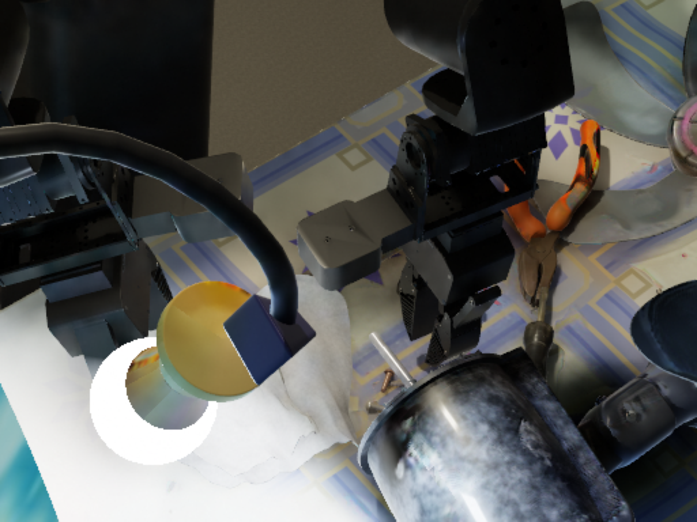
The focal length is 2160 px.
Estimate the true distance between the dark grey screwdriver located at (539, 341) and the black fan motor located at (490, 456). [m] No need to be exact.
0.2 meters.
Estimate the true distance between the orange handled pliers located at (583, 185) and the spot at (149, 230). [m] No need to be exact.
0.5 meters.
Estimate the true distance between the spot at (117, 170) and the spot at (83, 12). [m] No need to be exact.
0.4 meters.
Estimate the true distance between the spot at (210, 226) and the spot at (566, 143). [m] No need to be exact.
0.6 meters.
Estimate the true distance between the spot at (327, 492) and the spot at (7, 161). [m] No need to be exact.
0.5 meters.
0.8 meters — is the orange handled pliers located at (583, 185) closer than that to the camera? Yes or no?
No.
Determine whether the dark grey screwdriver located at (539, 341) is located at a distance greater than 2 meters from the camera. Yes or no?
No.
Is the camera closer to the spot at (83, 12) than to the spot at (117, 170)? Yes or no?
No.
